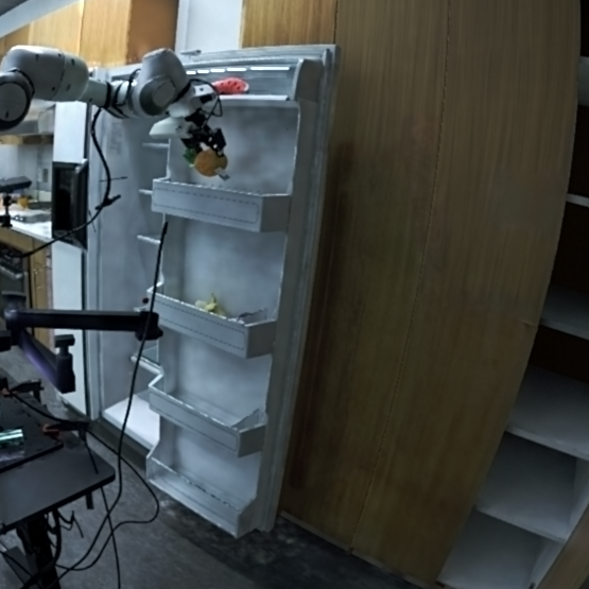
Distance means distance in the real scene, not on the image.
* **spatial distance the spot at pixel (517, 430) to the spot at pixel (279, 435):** 2.3 feet.
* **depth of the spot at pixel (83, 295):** 6.1 feet.
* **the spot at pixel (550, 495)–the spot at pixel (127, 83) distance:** 5.8 feet.
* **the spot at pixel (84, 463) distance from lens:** 2.7 feet.
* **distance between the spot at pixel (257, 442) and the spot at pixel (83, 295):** 3.4 feet.
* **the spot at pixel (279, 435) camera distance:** 4.7 feet.
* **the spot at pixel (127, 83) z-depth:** 3.2 feet.
